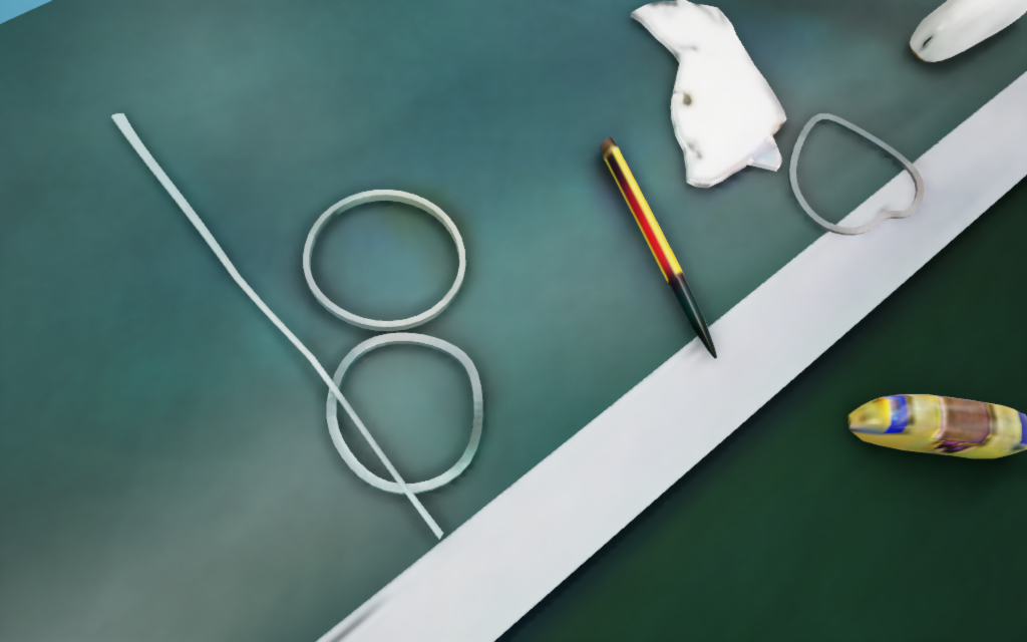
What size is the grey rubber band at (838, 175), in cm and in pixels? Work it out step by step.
True size: about 7.6 cm
Endpoints: (792, 148), (906, 217)
Apparent size = sqrt((906 - 792)^2 + (217 - 148)^2) = 133 px
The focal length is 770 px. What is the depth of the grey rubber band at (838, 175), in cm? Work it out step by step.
Distance from the camera = focal length * true size / apparent size = 770 * 7.6 / 133 = 44.0 cm
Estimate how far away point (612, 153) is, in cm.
42.9
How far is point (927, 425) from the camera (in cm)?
38.3
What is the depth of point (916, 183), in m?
0.454
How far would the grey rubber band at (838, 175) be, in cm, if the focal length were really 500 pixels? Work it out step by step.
Distance from the camera = focal length * true size / apparent size = 500 * 7.6 / 133 = 28.6 cm
